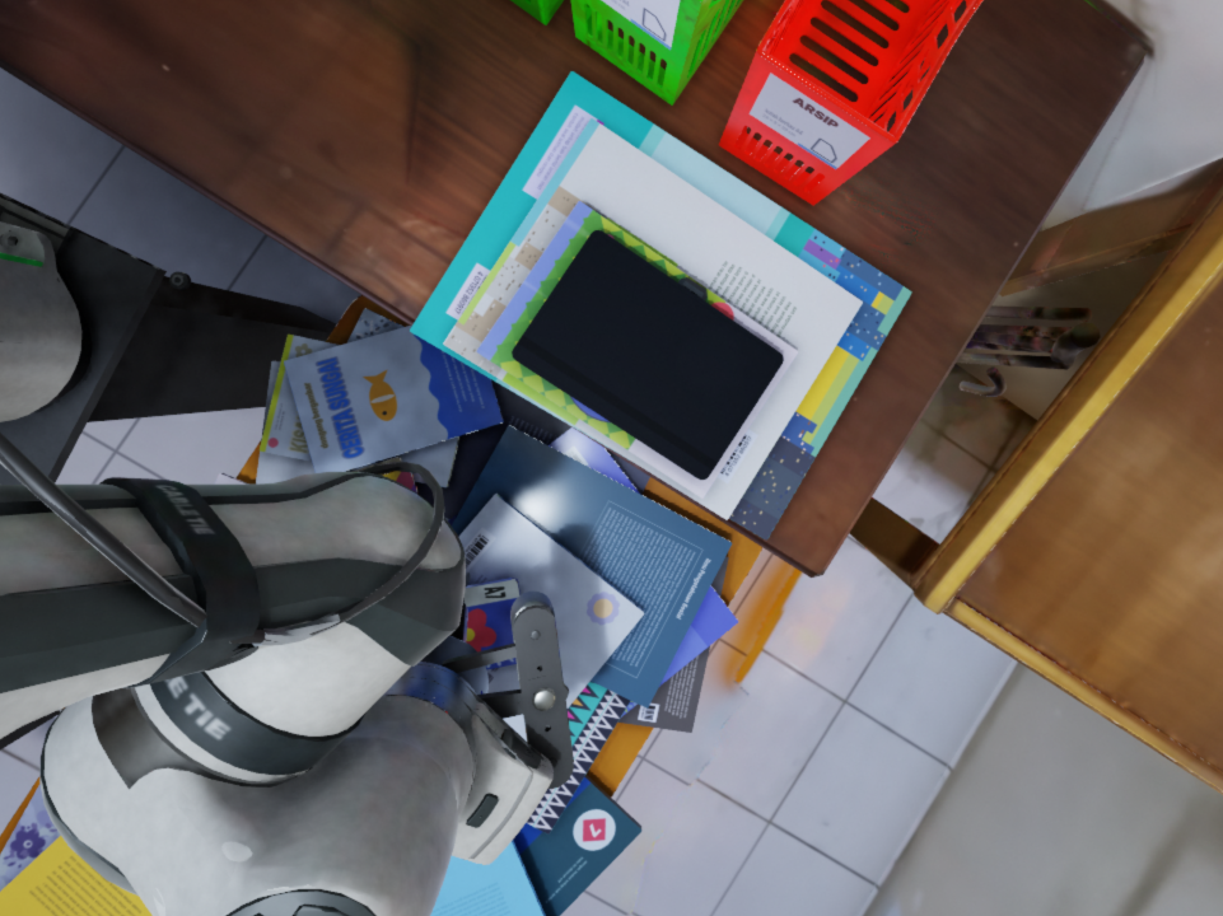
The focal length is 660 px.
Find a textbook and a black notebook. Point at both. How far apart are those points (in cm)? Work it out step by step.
Textbook: at (754, 501), depth ≈ 44.5 cm
Black notebook: at (670, 392), depth ≈ 40.5 cm
Difference across the image ≈ 9.2 cm
Depth difference = 44.5 - 40.5 = 4.0 cm
Distance = sqrt(difference across the image^2 + depth difference^2) = sqrt(9.2^2 + 4.0^2) = 10.0 cm
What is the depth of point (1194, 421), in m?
0.505
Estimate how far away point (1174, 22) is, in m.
0.468
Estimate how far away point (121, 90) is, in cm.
40.5
